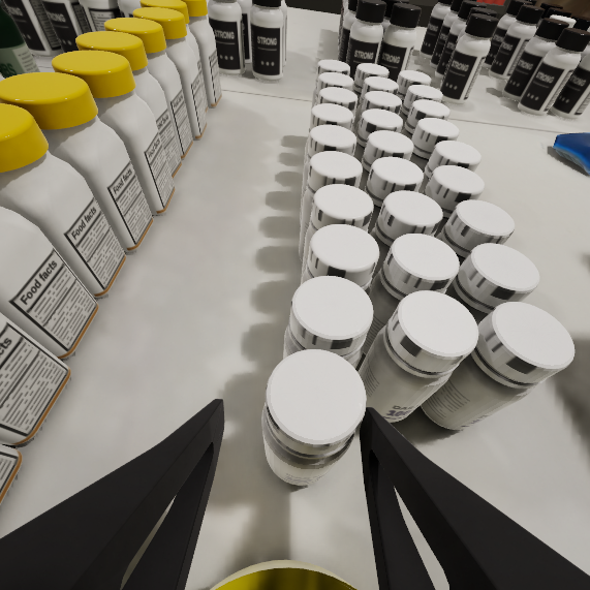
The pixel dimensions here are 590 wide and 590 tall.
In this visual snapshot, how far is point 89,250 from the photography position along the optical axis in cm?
19.6

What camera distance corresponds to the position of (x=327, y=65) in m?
0.327

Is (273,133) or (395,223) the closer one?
(395,223)

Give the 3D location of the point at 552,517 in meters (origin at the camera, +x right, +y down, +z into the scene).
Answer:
(0.136, 0.117, 0.135)

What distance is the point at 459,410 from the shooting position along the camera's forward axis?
0.143 meters

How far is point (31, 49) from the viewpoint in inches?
19.86

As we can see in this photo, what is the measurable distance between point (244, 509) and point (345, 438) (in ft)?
0.283

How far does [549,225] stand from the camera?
1.013ft

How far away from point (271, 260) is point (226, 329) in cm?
7.4

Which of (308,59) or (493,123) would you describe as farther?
(308,59)

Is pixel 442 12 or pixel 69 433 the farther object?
pixel 442 12

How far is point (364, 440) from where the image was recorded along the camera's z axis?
0.100 meters

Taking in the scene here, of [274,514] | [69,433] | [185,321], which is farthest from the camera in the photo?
[185,321]

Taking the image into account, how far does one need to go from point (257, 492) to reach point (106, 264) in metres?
0.178

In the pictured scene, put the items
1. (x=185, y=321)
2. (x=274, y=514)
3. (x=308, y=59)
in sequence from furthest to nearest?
(x=308, y=59) → (x=185, y=321) → (x=274, y=514)

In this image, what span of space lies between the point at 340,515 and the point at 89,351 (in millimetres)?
175

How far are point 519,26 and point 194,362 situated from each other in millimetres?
824

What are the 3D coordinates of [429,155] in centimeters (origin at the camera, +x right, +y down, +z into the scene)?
(11.1, -11.0, 24.9)

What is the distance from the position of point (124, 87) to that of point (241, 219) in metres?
0.113

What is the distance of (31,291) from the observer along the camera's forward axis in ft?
0.508

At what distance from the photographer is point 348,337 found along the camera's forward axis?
11.1 centimetres

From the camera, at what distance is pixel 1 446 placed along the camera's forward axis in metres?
0.136

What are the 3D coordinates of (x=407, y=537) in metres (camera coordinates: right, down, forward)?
(0.033, 0.071, 0.076)
